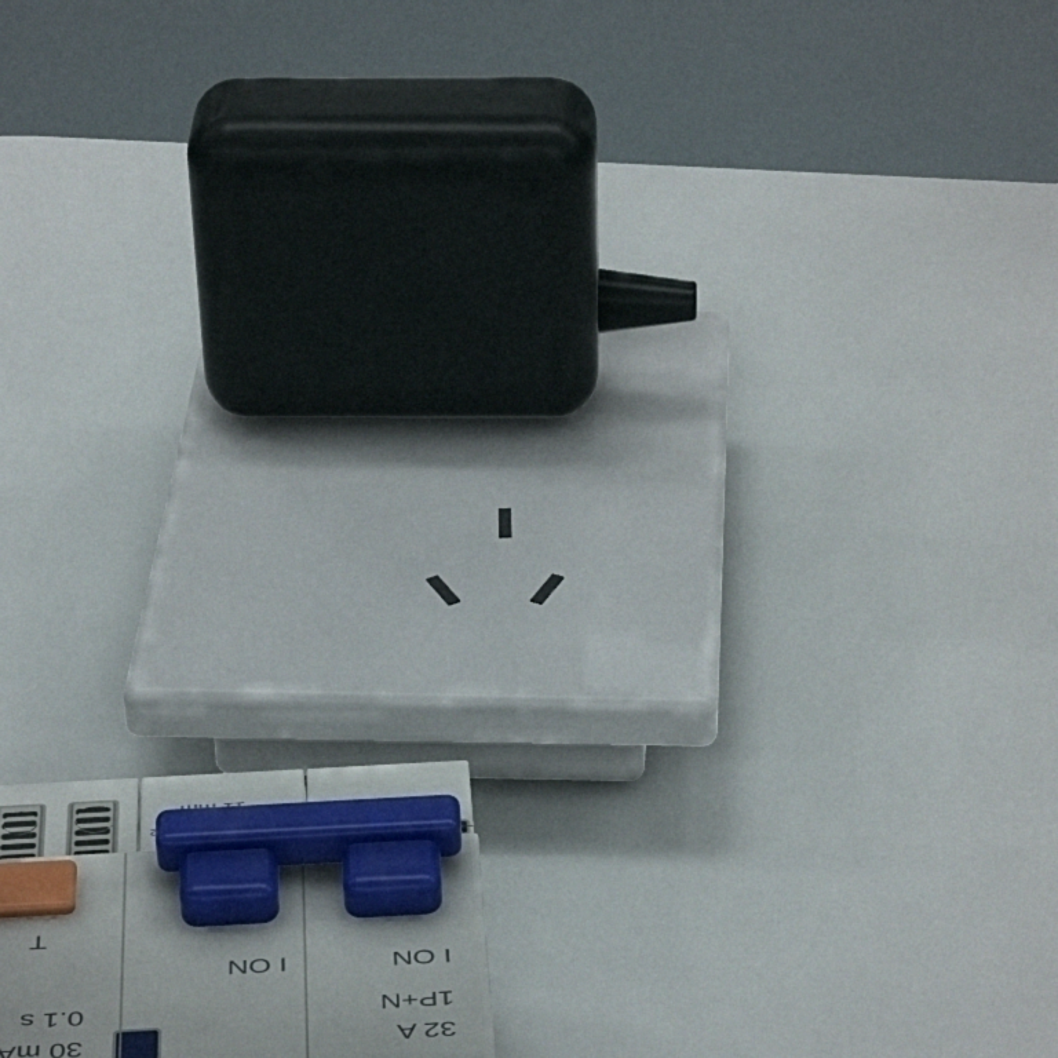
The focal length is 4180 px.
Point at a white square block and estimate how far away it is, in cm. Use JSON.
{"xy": [374, 491], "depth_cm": 58.8}
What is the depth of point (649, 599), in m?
0.565
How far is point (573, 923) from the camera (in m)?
0.545
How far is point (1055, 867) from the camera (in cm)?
55.2
